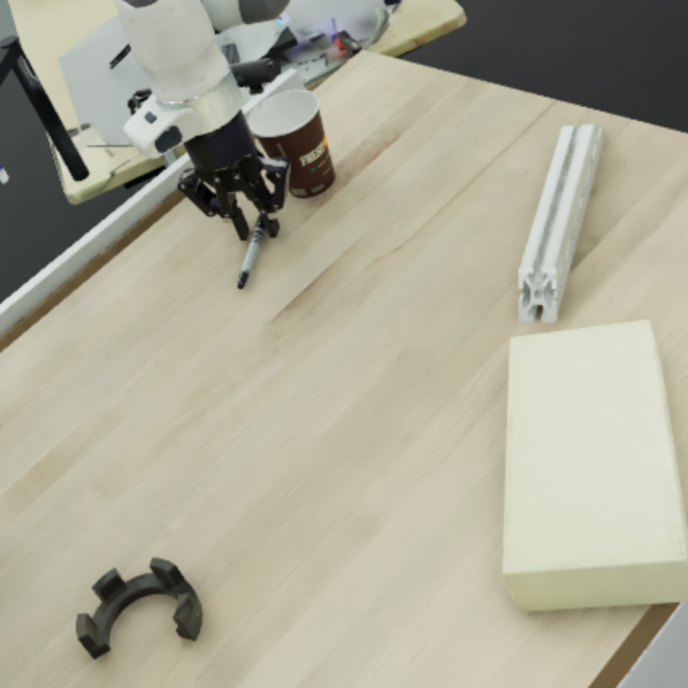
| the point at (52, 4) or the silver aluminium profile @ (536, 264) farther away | The point at (52, 4) |
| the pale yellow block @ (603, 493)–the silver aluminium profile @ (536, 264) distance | 0.32 m |
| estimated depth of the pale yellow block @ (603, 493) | 1.03 m |
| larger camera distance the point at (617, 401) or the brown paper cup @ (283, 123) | The brown paper cup @ (283, 123) |
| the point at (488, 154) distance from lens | 1.48 m |
